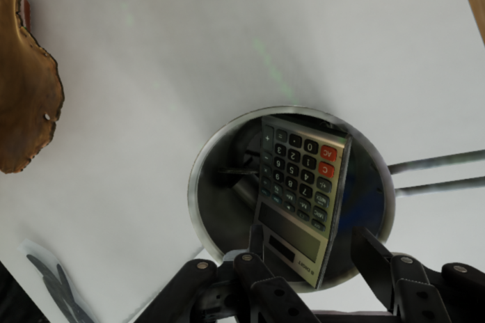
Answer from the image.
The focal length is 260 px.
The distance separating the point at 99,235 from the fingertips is 37 centimeters.
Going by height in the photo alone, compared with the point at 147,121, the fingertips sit lower.
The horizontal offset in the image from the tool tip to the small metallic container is 4 centimeters to the left.
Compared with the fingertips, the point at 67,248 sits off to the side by 33 centimeters to the left.
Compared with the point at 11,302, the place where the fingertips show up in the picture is higher.
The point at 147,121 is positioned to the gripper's left.
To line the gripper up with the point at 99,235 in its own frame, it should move 27 centimeters to the left and 11 centimeters down.
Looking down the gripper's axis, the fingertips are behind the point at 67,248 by 24 centimeters.
